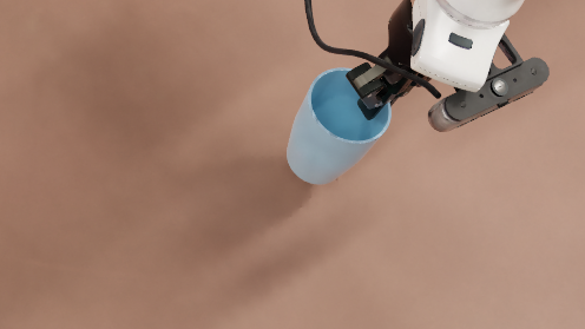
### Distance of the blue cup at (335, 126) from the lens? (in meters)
2.71

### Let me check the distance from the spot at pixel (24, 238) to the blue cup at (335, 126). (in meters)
0.31

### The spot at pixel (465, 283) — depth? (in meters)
2.75

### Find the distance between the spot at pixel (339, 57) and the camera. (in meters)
2.82

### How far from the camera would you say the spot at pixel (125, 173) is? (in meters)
2.68

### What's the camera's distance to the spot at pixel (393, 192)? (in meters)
2.77

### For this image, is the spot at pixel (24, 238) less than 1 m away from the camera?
No.

